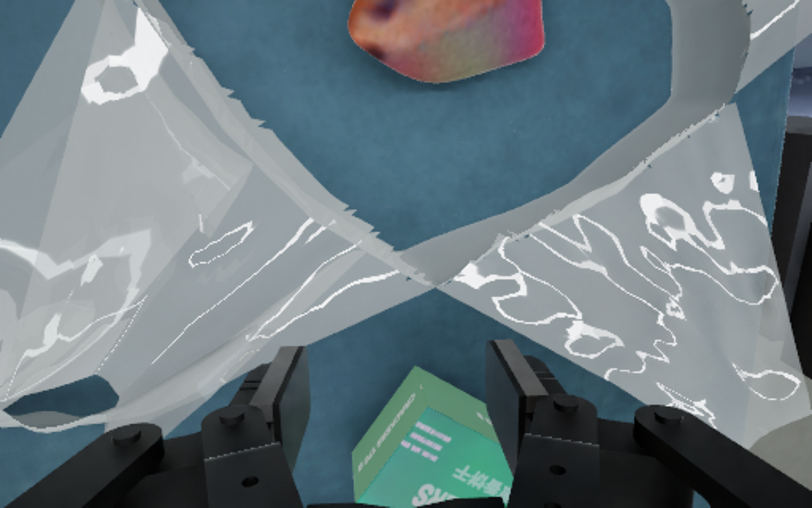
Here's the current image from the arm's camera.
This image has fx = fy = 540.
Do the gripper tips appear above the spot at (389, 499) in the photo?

Yes.

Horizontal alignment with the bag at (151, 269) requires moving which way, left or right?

Left.

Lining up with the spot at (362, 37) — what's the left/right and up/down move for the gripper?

13mm to the left, 112mm up.

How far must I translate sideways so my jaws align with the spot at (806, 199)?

264mm to the right.

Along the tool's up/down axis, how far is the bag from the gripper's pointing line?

8mm up.

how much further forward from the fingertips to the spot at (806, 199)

Approx. 191mm.

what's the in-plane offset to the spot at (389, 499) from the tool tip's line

3mm to the left, 135mm down.

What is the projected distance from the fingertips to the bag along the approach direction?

Approx. 102mm.

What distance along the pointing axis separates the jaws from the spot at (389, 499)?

Approx. 131mm.

